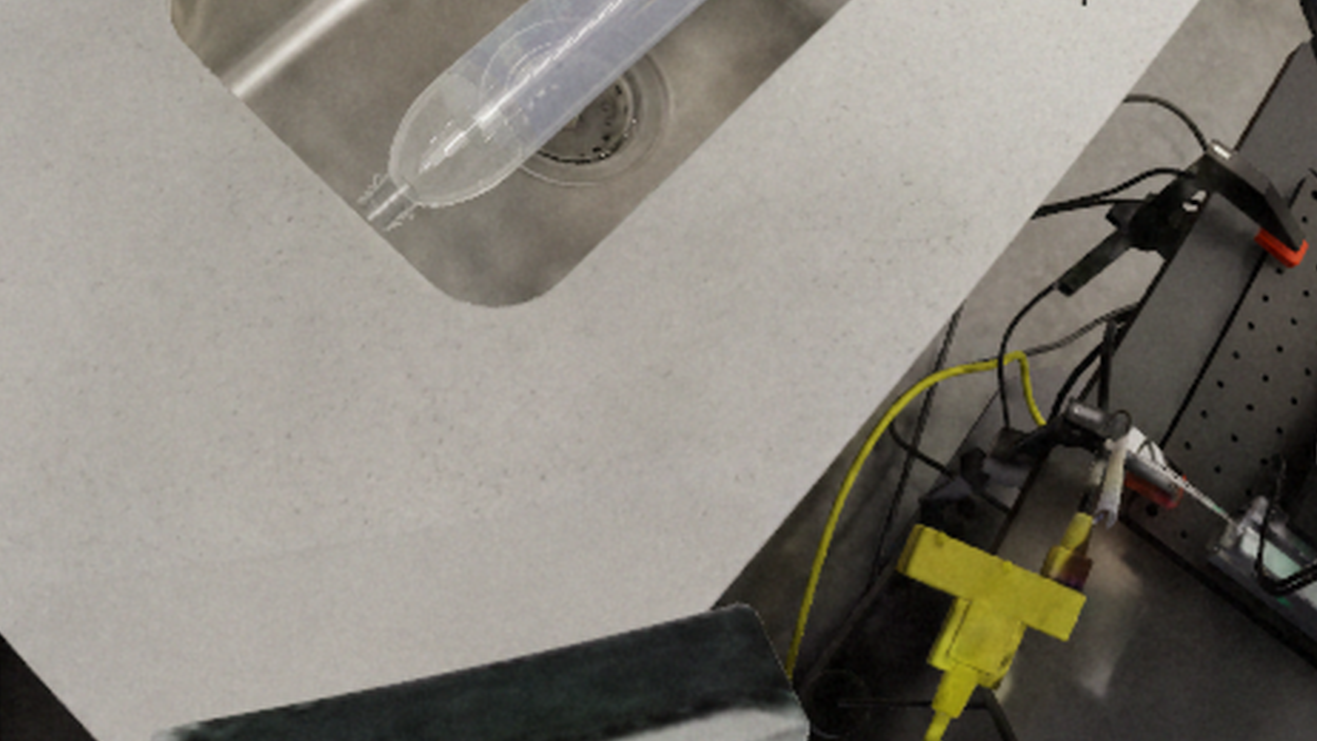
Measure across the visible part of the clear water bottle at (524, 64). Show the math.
True span ≈ 7.1 cm
Opposite edges: (493, 29), (572, 119)
Span in the image = √((572 - 493)² + (119 - 29)²) = 120 px
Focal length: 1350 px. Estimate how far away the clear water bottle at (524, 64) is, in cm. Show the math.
Distance from the camera = focal length · true span / span in the image = 1350 · 7.1 / 120 = 79.9 cm
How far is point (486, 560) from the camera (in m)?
0.561
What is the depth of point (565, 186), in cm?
80.7
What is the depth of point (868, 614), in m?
1.389
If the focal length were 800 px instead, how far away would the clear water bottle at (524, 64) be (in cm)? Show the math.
Distance from the camera = focal length · true span / span in the image = 800 · 7.1 / 120 = 47.3 cm
